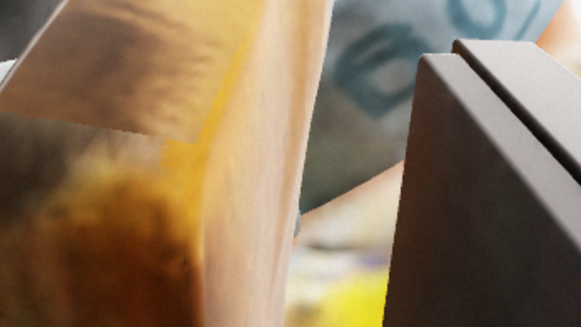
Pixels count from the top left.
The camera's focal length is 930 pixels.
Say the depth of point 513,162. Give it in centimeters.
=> 5.8 centimeters
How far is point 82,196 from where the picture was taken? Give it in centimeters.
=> 7.2 centimeters
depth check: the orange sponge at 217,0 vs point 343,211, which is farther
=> point 343,211
